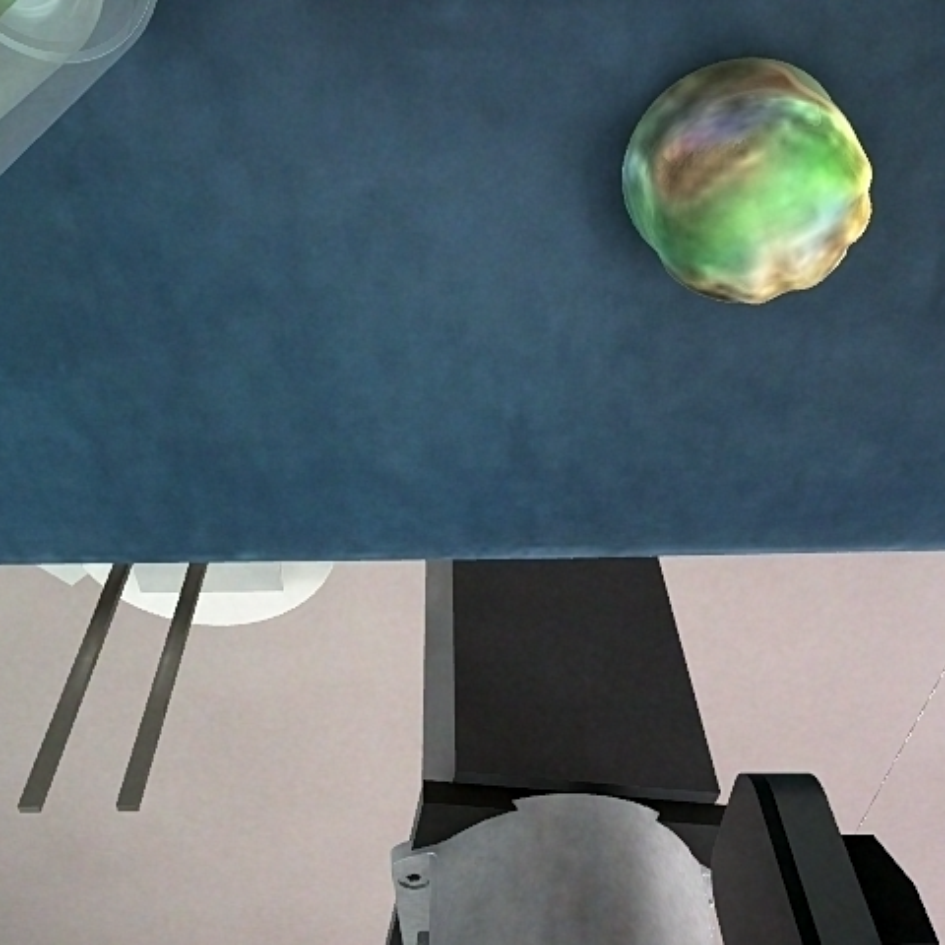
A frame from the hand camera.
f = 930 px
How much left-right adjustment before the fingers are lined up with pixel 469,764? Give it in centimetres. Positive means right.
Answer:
3
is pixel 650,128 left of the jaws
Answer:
No
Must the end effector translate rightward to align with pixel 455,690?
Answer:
Yes
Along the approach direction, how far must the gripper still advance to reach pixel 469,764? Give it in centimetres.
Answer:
22
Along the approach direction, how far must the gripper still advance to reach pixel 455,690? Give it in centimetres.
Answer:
27
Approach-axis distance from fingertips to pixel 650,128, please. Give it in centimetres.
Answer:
20
